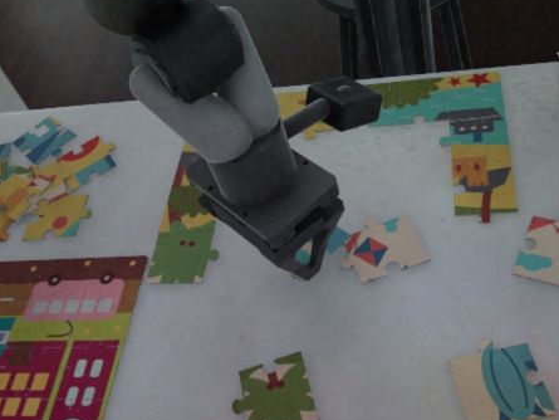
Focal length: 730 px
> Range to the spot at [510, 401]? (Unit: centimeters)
49.4 cm.
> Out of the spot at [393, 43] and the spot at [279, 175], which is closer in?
The spot at [279, 175].
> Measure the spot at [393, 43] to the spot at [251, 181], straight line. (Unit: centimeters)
65.7 cm.
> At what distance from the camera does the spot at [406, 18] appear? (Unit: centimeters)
104.5 cm.
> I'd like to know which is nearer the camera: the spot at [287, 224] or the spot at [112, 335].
The spot at [287, 224].
